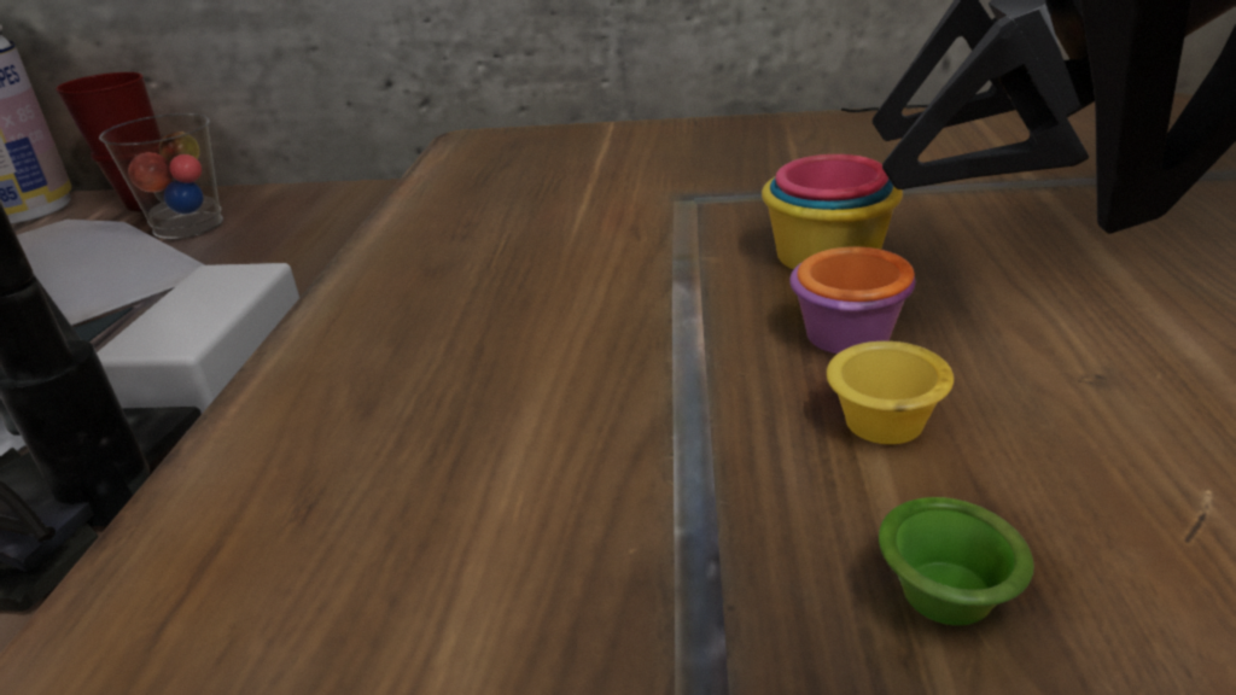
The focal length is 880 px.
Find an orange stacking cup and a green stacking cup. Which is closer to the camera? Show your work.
Orange stacking cup: at (872, 268), depth ≈ 48.8 cm
Green stacking cup: at (925, 544), depth ≈ 33.4 cm
Depths: 33.4 < 48.8
Answer: green stacking cup
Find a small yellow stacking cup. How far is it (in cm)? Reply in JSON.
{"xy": [905, 386], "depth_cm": 42.3}
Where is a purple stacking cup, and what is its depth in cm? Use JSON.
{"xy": [832, 331], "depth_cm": 46.5}
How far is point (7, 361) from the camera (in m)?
0.43
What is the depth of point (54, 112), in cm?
95.1
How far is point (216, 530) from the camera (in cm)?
38.7
